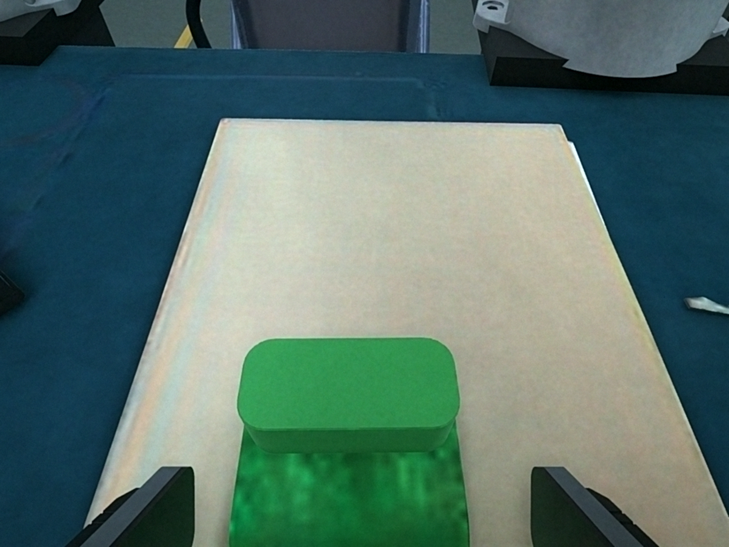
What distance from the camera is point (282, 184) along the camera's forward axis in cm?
25.1

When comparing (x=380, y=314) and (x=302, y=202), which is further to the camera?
(x=302, y=202)

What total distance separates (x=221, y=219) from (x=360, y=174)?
0.08 m

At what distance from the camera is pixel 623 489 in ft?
0.52

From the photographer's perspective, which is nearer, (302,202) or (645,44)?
(302,202)

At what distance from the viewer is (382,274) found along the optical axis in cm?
21.4

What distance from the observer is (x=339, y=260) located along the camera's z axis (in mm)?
219

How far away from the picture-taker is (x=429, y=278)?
0.21m

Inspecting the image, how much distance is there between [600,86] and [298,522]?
339 millimetres

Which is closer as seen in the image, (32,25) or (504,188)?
(504,188)

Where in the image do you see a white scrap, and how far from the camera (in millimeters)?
(697, 304), 213 millimeters

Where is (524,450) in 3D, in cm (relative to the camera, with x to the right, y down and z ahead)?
(5.8, 6.4, 16.7)

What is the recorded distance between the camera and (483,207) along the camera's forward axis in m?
0.24

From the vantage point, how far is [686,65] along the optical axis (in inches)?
12.17

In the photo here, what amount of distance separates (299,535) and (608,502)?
7.5cm

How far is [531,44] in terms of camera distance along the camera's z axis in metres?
0.32

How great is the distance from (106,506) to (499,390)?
14.6 centimetres

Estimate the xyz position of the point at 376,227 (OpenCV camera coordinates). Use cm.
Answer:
(0.6, -2.4, 23.3)
